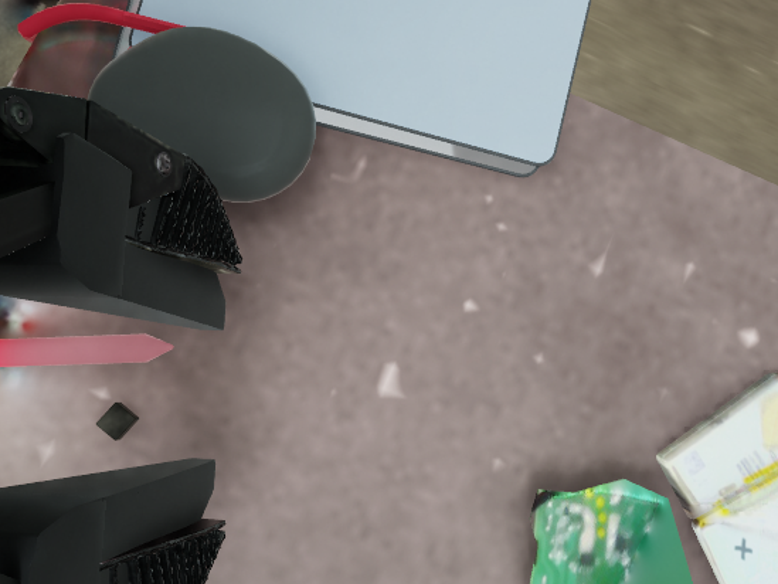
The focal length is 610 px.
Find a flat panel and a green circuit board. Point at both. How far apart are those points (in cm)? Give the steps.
Flat panel: pixel (330, 124), depth: about 22.3 cm
Green circuit board: pixel (577, 583), depth: about 20.6 cm
Difference across the image: about 18.2 cm
Depth difference = 22.3 - 20.6 = 1.7 cm
Distance = sqrt(difference across the image^2 + depth difference^2) = sqrt(18.2^2 + 1.7^2) = 18.3 cm
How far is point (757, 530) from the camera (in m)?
0.217
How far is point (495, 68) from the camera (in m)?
0.228
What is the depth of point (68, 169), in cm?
10.6
